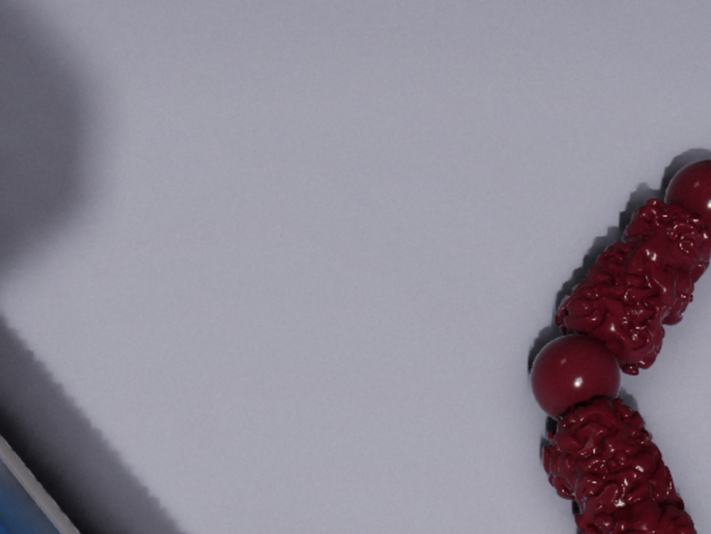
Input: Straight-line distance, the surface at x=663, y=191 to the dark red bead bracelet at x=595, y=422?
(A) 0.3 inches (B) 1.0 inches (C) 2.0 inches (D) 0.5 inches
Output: C
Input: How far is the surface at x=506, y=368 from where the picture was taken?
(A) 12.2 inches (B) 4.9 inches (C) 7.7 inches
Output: A
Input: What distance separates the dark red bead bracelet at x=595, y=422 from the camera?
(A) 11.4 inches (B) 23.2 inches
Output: A
